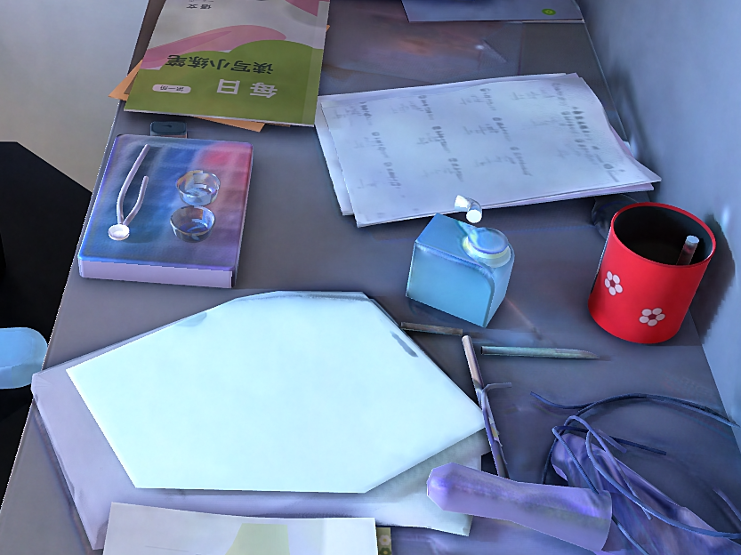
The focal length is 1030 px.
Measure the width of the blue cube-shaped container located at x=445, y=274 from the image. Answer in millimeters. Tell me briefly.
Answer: Somewhere near 89 mm.
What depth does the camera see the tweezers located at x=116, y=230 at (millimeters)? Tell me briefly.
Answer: Roughly 947 mm.
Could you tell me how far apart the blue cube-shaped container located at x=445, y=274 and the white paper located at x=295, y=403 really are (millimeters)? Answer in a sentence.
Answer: That's roughly 181 mm.
